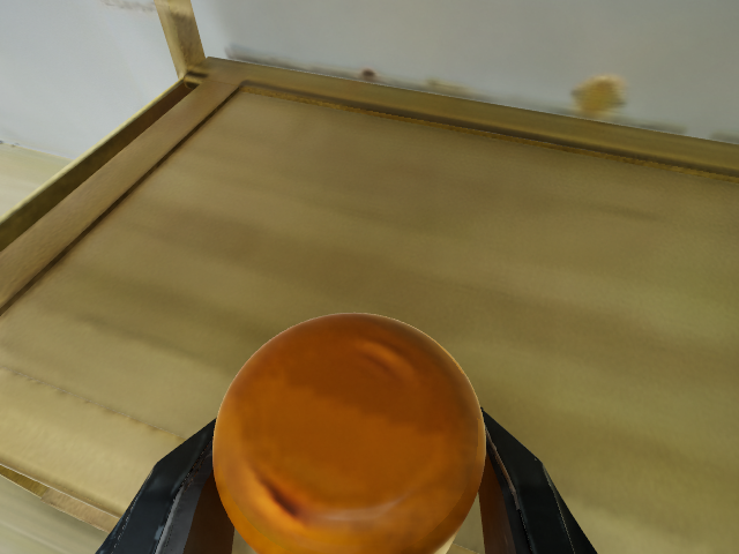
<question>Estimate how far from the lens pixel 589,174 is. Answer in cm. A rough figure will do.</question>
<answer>21 cm</answer>
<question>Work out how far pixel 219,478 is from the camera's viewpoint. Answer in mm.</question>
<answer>80 mm</answer>
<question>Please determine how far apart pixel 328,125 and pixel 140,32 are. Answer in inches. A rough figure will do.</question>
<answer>7 in</answer>
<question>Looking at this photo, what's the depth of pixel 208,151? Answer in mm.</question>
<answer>223 mm</answer>
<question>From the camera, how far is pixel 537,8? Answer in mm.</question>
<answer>213 mm</answer>
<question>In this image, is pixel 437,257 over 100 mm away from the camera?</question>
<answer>Yes</answer>
